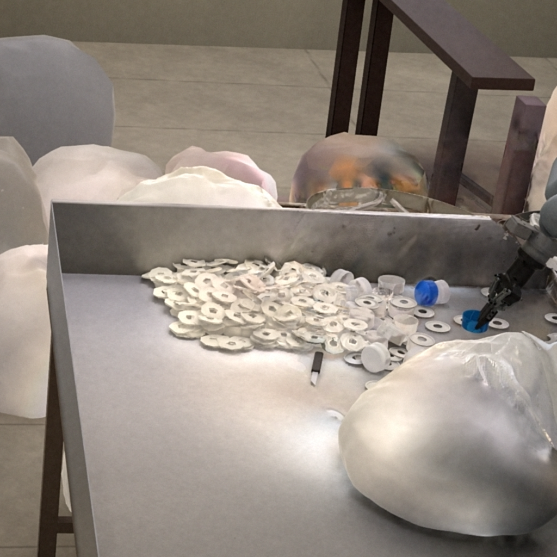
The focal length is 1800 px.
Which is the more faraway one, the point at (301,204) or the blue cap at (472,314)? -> As for the point at (301,204) and the blue cap at (472,314), the farther away is the point at (301,204).
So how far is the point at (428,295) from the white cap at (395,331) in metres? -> The real-world distance between the point at (428,295) and the white cap at (395,331) is approximately 0.24 metres.
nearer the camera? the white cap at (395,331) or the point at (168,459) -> For the white cap at (395,331) versus the point at (168,459), closer to the camera is the point at (168,459).
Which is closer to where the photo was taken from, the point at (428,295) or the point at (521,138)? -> Between the point at (428,295) and the point at (521,138), the one more in the foreground is the point at (428,295).
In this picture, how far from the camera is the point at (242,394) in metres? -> The depth of the point at (242,394) is 3.54 metres.
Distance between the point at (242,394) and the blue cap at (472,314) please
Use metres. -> Measured in 3D, the distance from the point at (242,394) to the blue cap at (472,314) is 0.59 metres.
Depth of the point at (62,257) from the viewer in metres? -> Looking through the camera, the point at (62,257) is about 3.96 metres away.
